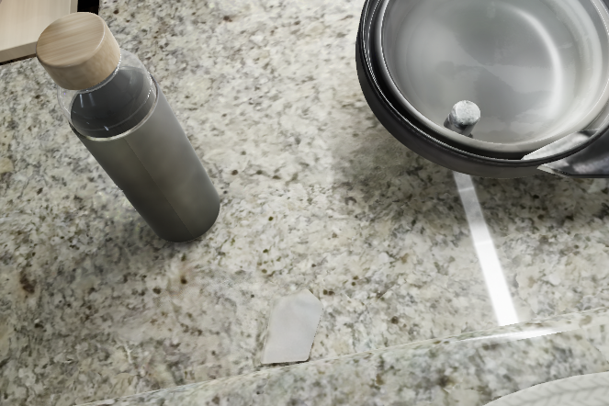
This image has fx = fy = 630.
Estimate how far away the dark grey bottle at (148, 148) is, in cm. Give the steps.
Physical size ≈ 6.9 cm
Opposite edges: (107, 173), (182, 129)
Size in pixels = sqrt((182 - 107)^2 + (173 - 129)^2) = 87 px
Depth = focal length * physical size / size in pixels = 630 * 6.9 / 87 = 50.0 cm
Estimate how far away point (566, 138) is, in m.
0.496
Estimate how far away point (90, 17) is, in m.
0.414
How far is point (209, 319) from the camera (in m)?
0.545
